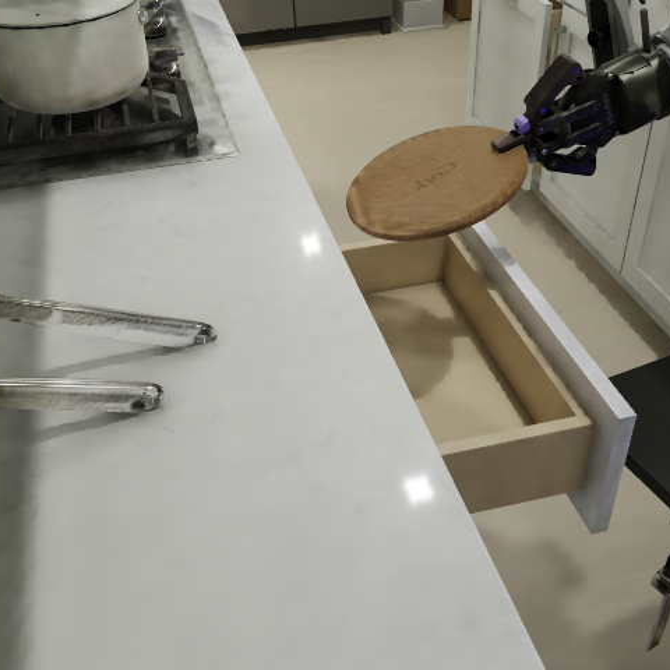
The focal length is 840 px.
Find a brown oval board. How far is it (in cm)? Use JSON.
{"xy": [447, 164], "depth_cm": 85.4}
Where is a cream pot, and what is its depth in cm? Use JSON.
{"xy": [119, 52], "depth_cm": 99.1}
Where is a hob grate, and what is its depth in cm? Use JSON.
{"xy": [60, 151], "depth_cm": 97.0}
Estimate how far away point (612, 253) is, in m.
2.222
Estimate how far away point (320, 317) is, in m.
0.748
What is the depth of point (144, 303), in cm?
77.7
